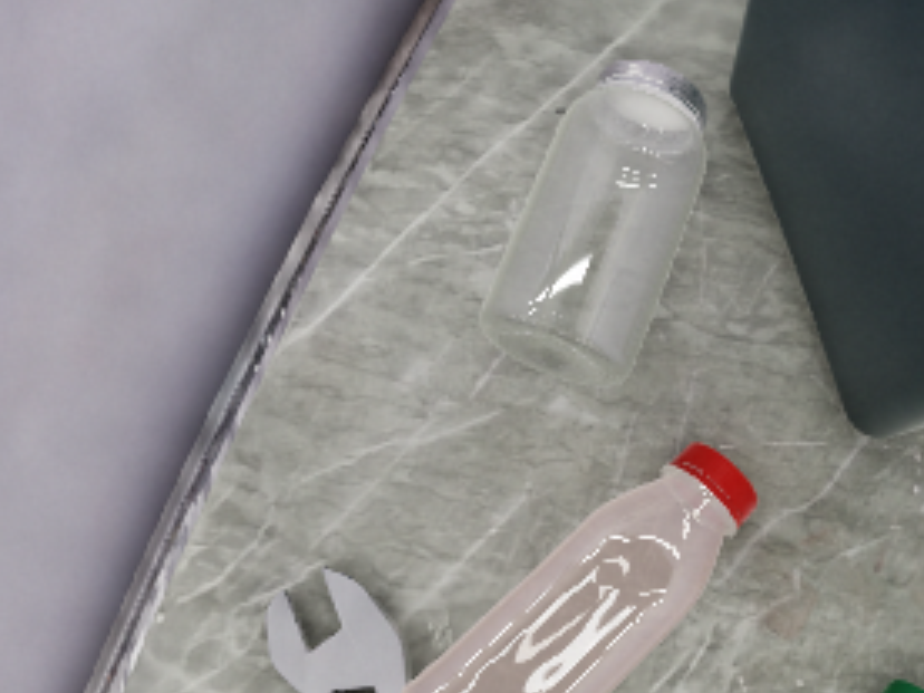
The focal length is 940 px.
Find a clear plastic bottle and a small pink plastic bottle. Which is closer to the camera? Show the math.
Clear plastic bottle: at (557, 309), depth: about 36.1 cm
Small pink plastic bottle: at (527, 664), depth: about 31.9 cm
Compare the depths: 31.9 < 36.1
Closer: small pink plastic bottle
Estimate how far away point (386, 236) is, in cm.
44.6
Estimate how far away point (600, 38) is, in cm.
49.7
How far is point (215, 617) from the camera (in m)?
0.371
